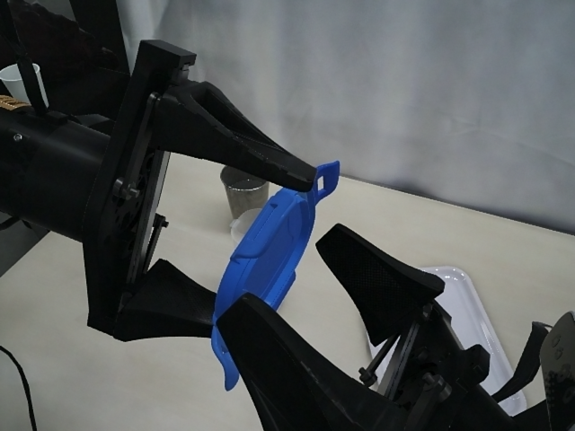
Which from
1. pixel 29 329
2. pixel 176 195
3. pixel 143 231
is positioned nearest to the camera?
pixel 143 231

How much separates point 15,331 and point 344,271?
2.062 feet

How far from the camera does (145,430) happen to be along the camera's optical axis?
1.878 feet

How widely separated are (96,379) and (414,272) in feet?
1.77

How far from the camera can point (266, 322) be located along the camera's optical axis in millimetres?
164

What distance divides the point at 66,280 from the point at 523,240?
81.6 cm

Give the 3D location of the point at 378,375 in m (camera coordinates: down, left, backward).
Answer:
(0.224, -0.127, -0.612)

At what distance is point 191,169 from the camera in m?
0.96

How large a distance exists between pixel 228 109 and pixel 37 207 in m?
0.10

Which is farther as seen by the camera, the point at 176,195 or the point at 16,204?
the point at 176,195

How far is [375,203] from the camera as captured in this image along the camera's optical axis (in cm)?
87.9

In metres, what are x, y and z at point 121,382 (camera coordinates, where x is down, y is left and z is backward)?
(0.236, 0.234, -0.618)

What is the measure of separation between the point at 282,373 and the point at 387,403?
0.130 feet

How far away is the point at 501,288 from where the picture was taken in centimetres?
73.2

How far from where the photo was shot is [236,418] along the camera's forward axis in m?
0.58

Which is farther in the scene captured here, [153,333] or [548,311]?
[548,311]

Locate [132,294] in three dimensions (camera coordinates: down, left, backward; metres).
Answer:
(0.043, 0.084, -0.239)

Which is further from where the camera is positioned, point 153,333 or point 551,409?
point 153,333

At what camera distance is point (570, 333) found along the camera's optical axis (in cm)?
17.5

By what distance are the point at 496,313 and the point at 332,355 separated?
27.5 cm

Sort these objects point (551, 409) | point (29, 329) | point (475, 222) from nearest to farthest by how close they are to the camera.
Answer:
1. point (551, 409)
2. point (29, 329)
3. point (475, 222)

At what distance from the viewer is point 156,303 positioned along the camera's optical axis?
23.4 centimetres

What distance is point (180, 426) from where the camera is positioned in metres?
0.58
